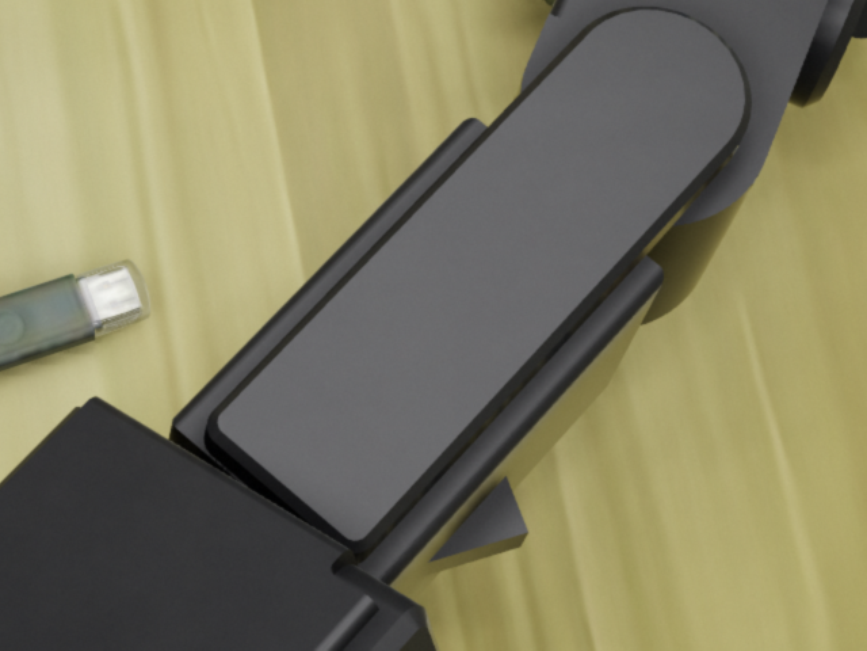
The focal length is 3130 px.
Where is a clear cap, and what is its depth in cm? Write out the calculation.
Position in the image: (110, 292)
Endpoints: (106, 264), (126, 326)
Size in pixels = √((126 − 106)² + (326 − 264)²) = 65 px
Real size ≈ 1.7 cm
Distance from the camera = focal length × real size ÷ size in pixels = 3130 × 1.7 ÷ 65 = 81.9 cm
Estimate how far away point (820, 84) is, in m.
0.732
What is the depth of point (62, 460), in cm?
64.3
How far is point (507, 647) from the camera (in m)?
0.808
